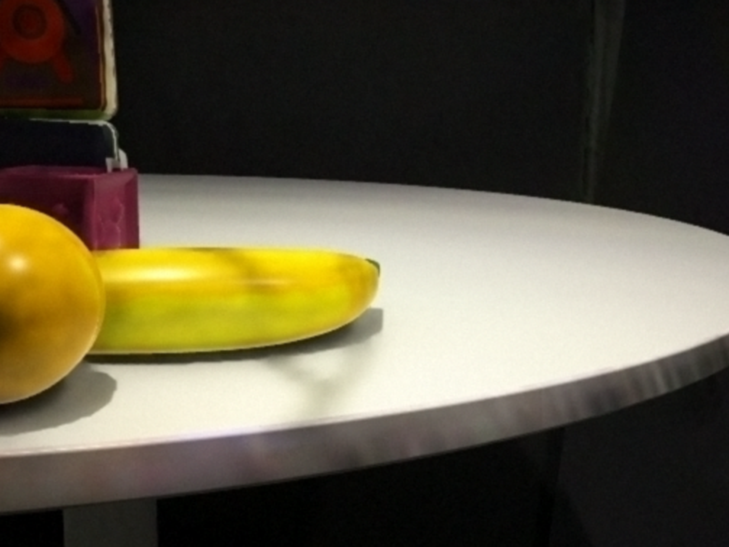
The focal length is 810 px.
### What's the as-the-crow-flies distance from the spot at pixel (686, 67) to the yellow banana at (345, 285), in m?
0.965 m

### How far off is the spot at pixel (64, 479) from whoever took this picture, in m?
0.195 m

### Tell me how far into the scene the spot at pixel (239, 191) sits, measured from the camera. I need it in m.
0.907 m

### Pick the nearer of the spot at pixel (567, 103) and the yellow banana at (345, 285).
The yellow banana at (345, 285)

### More than 1 m between the camera and the spot at pixel (218, 243)? (yes/no)
No

### How much is the distance from the spot at pixel (218, 243) to the spot at pixel (239, 191), in m?
0.395 m

### Does the camera see the spot at pixel (118, 167) from a shorter distance than the spot at pixel (683, 479)? (yes/no)
Yes

